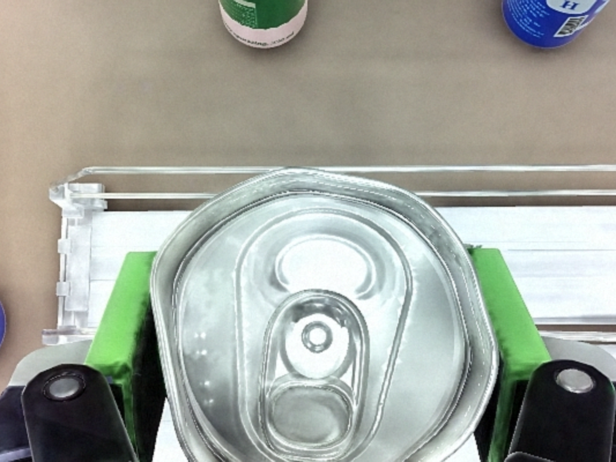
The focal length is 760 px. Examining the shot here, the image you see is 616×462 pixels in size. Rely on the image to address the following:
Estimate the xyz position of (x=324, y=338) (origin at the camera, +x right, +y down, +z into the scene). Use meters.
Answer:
(0.002, 0.016, 0.113)

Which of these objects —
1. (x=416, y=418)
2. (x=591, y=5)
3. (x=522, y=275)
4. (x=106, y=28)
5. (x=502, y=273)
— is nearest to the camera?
(x=416, y=418)

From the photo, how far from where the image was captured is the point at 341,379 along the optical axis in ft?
0.366

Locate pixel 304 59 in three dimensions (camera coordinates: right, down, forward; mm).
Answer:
(-2, -103, 459)

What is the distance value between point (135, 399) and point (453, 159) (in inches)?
14.21

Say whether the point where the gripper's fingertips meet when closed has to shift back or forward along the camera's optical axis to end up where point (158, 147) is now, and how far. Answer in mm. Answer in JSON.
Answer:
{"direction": "forward", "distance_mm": 292}

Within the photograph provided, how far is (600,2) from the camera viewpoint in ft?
1.326

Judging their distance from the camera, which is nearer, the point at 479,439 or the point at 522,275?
the point at 479,439

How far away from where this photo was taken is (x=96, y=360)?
0.113 m

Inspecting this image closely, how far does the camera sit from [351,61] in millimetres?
460

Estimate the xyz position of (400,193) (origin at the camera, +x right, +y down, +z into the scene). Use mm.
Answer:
(14, -6, 114)

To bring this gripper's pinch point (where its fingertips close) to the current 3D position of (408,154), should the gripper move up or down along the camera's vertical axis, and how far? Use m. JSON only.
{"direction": "up", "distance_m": 0.056}

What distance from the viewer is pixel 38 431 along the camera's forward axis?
9.7 cm

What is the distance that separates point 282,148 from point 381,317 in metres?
0.342

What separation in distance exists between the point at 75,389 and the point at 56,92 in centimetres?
38.2

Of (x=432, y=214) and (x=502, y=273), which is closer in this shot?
(x=432, y=214)

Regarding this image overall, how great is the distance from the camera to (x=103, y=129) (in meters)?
0.449

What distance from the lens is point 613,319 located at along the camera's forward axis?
0.428m

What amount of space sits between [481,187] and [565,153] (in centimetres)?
5.5

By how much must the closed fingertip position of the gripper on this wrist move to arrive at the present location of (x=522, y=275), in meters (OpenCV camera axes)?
(0.120, 0.015, 0.276)

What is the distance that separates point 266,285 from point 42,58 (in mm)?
390

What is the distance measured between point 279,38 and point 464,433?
0.366 meters

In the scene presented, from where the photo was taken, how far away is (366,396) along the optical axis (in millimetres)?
113

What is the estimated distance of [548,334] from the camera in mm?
355

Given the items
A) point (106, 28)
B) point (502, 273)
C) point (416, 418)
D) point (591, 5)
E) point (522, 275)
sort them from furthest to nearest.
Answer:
point (106, 28)
point (522, 275)
point (591, 5)
point (502, 273)
point (416, 418)

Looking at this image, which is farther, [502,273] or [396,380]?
[502,273]

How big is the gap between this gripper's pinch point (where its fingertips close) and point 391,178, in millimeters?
299
